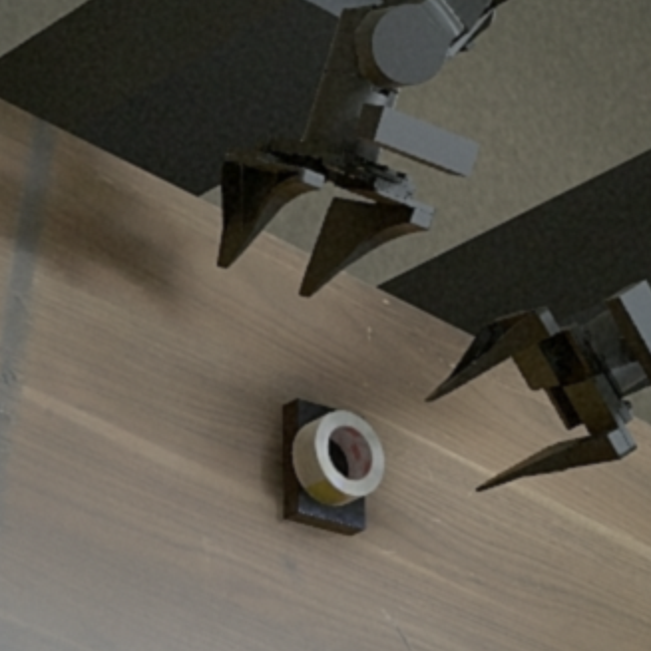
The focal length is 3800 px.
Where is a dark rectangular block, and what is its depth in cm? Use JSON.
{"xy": [337, 516], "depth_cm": 285.2}
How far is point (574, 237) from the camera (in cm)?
349.9
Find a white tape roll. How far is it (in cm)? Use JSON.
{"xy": [331, 486], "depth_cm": 282.5}
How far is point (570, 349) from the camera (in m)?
2.792
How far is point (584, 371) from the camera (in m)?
2.788
